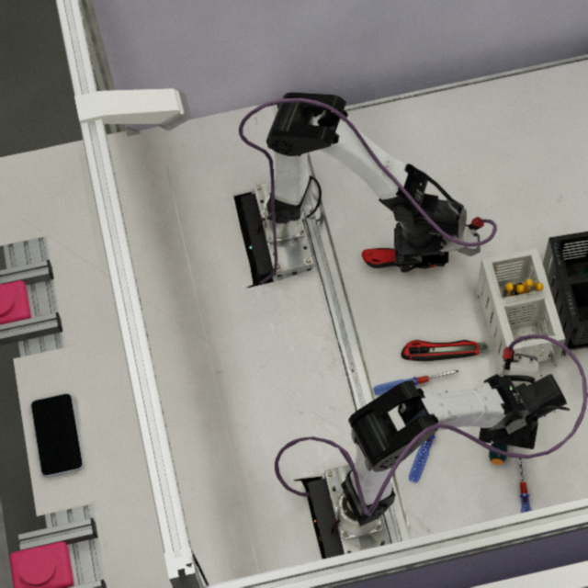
The red utility knife at (378,261) lies at roughly 2.97 metres from the camera.
The phone lies at roughly 2.86 metres from the camera.
From the image, the width of the phone is estimated at 0.08 metres.
Measured along its longest side, the phone is about 0.16 metres.
